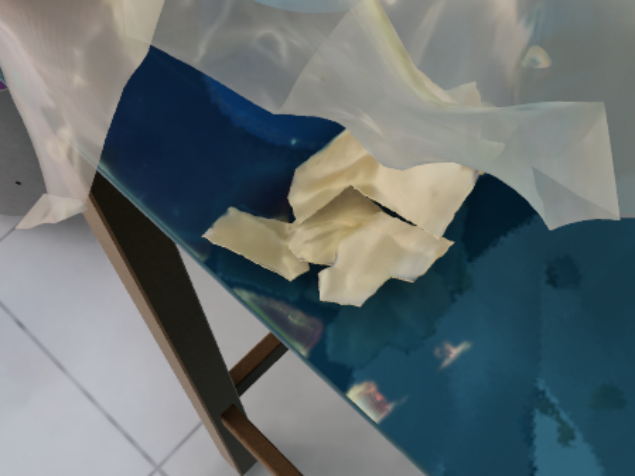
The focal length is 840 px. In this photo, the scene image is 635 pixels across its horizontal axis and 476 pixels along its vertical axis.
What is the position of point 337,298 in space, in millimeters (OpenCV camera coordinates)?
(5, 16, 230)

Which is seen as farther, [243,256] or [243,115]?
[243,115]

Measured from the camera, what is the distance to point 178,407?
102.7 cm

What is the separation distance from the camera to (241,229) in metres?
0.263

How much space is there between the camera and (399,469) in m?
0.981

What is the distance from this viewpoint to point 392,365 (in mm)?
245

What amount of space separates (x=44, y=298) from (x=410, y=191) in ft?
3.145

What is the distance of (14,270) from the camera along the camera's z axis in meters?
1.131

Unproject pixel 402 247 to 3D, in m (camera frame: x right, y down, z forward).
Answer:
(0.023, 0.003, 0.235)

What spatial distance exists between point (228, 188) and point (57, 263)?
0.918 metres

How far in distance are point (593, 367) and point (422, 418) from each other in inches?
1.94

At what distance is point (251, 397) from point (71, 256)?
1.066 feet

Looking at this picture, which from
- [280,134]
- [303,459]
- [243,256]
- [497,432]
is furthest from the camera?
[303,459]

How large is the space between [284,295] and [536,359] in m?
0.074

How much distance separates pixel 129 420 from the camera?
1.023 meters

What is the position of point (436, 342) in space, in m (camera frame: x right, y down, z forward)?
(0.034, 0.030, 0.248)

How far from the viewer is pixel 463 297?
0.254m

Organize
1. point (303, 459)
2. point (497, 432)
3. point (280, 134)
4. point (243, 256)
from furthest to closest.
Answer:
point (303, 459), point (280, 134), point (243, 256), point (497, 432)

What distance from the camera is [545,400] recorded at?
0.238 meters

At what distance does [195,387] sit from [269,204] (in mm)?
471

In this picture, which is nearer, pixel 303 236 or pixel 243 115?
pixel 303 236

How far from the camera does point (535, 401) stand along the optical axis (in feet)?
0.782

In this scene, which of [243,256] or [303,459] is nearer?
[243,256]
